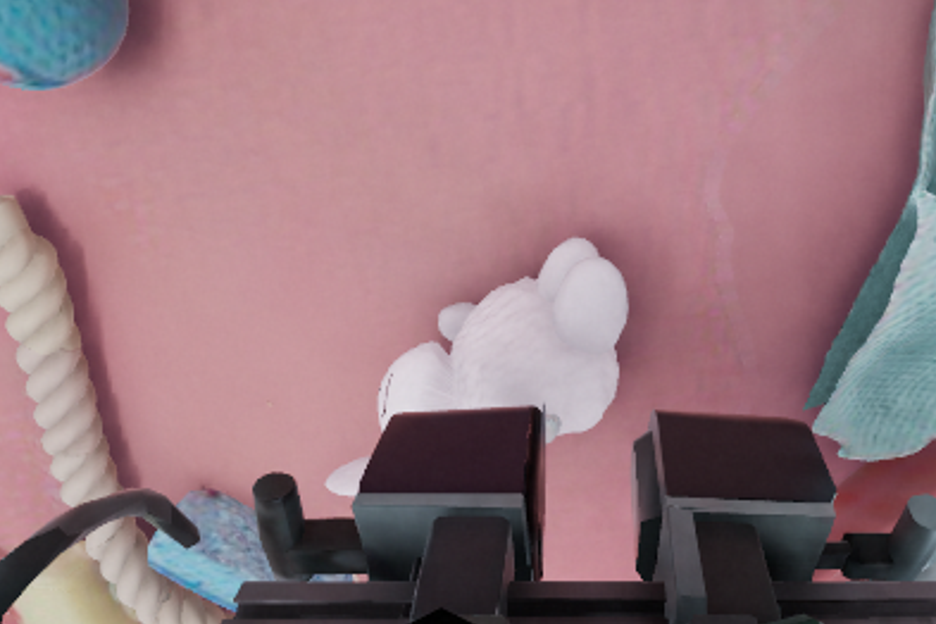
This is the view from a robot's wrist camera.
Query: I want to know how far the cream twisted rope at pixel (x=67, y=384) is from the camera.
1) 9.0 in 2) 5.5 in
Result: 1
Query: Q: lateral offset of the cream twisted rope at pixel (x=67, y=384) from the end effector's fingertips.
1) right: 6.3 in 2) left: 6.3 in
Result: 2
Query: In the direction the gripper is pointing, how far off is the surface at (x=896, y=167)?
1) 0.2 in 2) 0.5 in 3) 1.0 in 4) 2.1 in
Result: 4
